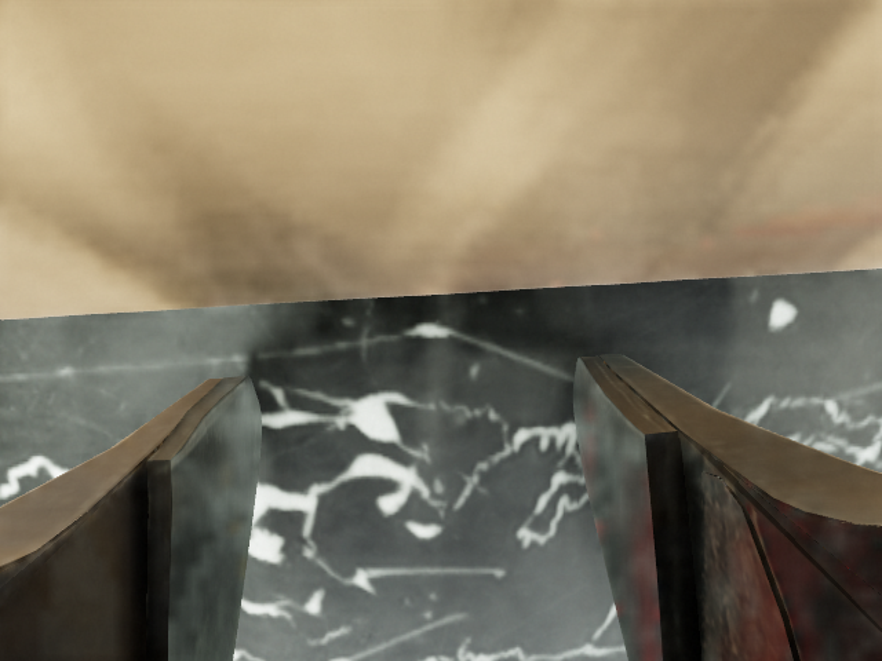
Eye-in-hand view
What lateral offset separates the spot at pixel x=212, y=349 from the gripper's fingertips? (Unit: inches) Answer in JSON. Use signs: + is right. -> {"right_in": -1.5}
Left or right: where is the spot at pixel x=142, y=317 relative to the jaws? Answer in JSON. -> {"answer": "left"}
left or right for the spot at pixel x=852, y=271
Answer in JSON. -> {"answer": "right"}
